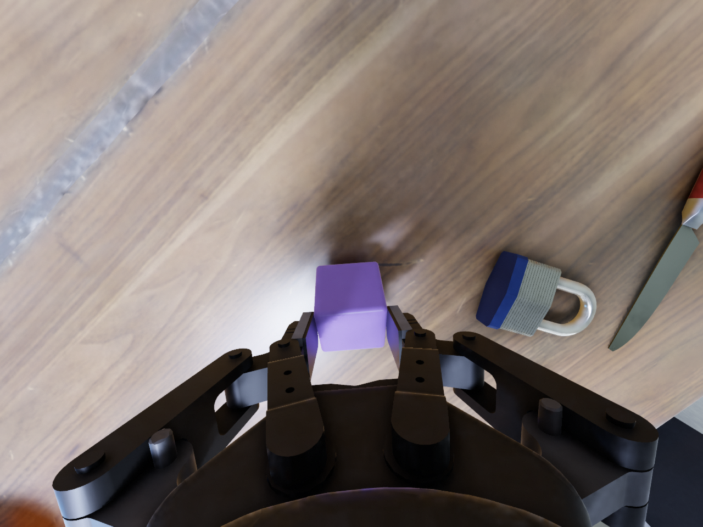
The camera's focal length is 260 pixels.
The knife at (x=670, y=255) is at a depth of 0.202 metres.
From the viewpoint of this photo, point (x=102, y=416) is 0.213 metres away.
Measured point to point, the purple block at (x=360, y=313) and the knife at (x=670, y=255) are 0.247 metres apart.
The nearer to the camera, of point (x=318, y=333) and point (x=19, y=397), is point (x=318, y=333).
Seen from the camera, the purple block at (x=360, y=313) lies at a depth of 0.146 metres.
